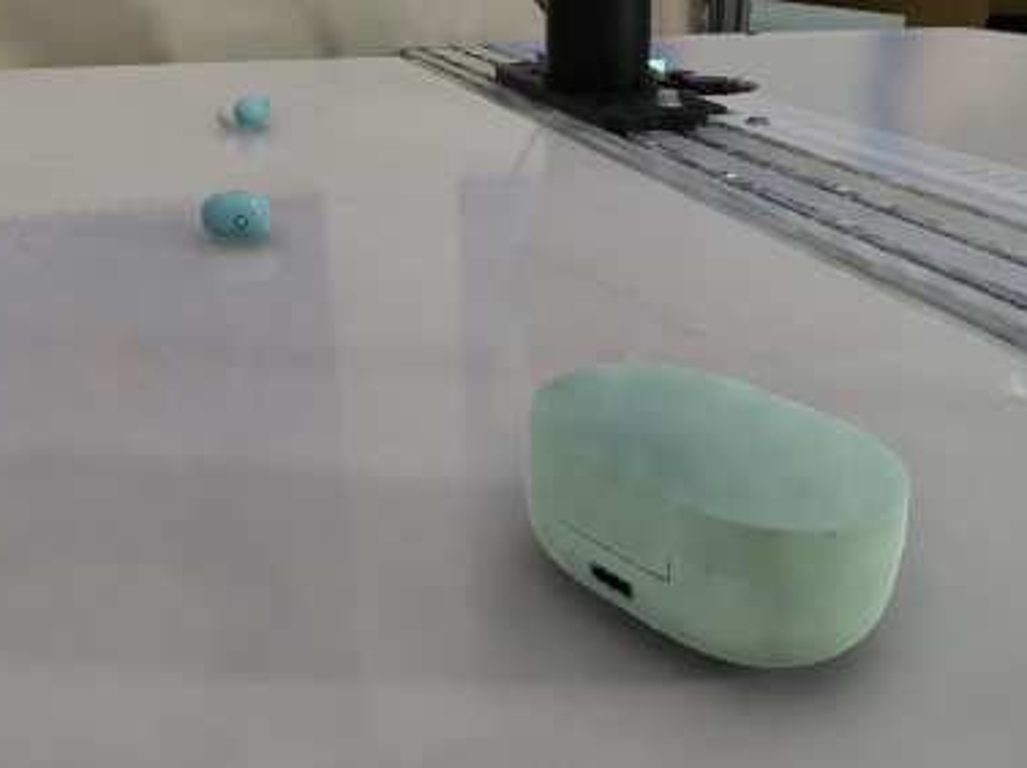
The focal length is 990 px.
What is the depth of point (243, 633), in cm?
14.2
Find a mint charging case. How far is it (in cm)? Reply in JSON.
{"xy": [758, 581], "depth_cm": 12.4}
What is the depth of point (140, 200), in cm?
36.6
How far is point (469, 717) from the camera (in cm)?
12.7
